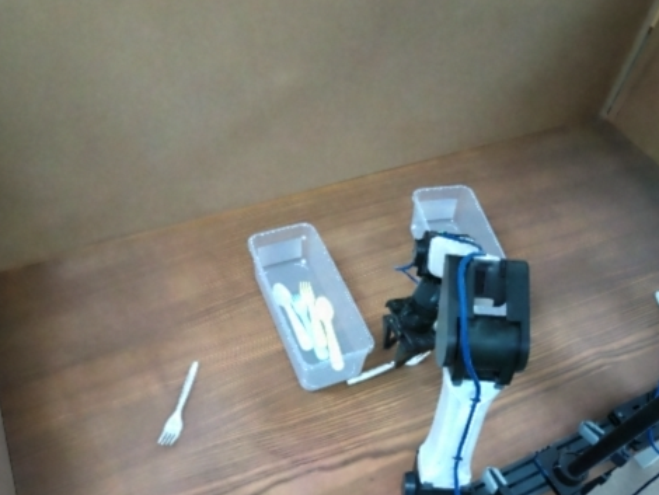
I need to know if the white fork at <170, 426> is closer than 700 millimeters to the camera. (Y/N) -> N
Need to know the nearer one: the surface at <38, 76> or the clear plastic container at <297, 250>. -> the surface at <38, 76>
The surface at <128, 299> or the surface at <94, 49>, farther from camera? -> the surface at <128, 299>
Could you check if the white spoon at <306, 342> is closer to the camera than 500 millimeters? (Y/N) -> N
